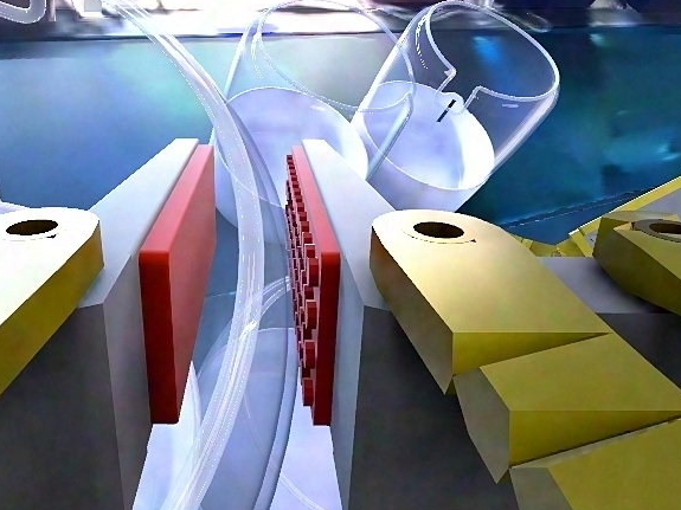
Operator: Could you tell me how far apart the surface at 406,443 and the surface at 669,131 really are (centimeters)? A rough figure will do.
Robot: approximately 117 centimetres
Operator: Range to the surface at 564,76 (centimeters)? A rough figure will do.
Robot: approximately 101 centimetres
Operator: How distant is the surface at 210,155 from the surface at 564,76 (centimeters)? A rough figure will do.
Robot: approximately 105 centimetres
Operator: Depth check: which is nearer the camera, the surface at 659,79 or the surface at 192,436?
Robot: the surface at 192,436
